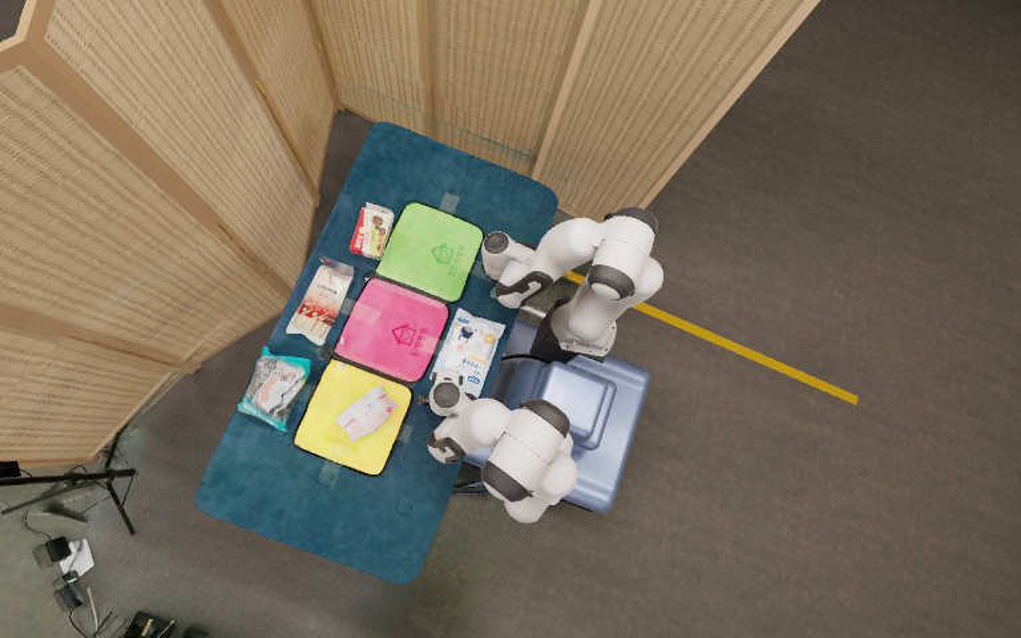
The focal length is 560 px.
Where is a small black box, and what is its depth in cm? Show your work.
Location: (60, 548)
Edge pixels: (63, 535), (77, 578)
Size in pixels = √((77 - 63)² + (578 - 535)²) = 45 px
Real size ≈ 16.8 cm
Distance from the camera = focal length × real size / size in pixels = 560 × 16.8 / 45 = 209.1 cm
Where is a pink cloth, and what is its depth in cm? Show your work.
Location: (402, 328)
Edge pixels: (342, 305), (442, 344)
Size in pixels = √((442 - 342)² + (344 - 305)²) = 107 px
Real size ≈ 34.7 cm
Distance from the camera = focal length × real size / size in pixels = 560 × 34.7 / 107 = 181.6 cm
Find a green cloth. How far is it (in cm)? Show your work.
Location: (420, 241)
Edge pixels: (392, 227), (477, 258)
Size in pixels = √((477 - 392)² + (258 - 227)²) = 90 px
Real size ≈ 30.4 cm
Distance from the camera = focal length × real size / size in pixels = 560 × 30.4 / 90 = 189.2 cm
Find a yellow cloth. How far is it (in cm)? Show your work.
Location: (371, 456)
Edge pixels: (327, 487), (374, 361)
Size in pixels = √((374 - 327)² + (487 - 361)²) = 134 px
Real size ≈ 40.2 cm
Distance from the camera = focal length × real size / size in pixels = 560 × 40.2 / 134 = 168.0 cm
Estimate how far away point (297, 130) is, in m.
2.195
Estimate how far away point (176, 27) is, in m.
1.282
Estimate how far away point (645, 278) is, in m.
1.278
